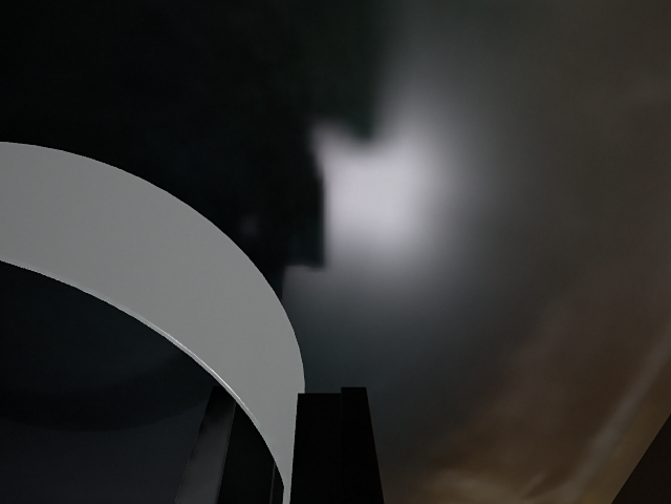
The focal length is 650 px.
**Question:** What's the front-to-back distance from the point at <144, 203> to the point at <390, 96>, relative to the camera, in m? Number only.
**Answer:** 0.030

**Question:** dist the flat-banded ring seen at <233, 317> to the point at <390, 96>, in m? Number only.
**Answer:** 0.060

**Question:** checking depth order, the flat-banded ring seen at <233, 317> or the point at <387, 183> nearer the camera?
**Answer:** flat-banded ring seen at <233, 317>

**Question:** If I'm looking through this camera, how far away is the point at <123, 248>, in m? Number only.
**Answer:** 0.091

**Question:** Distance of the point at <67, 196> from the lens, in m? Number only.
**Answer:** 0.094

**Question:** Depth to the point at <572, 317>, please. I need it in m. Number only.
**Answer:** 0.163

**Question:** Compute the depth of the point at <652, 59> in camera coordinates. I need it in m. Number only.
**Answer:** 0.131

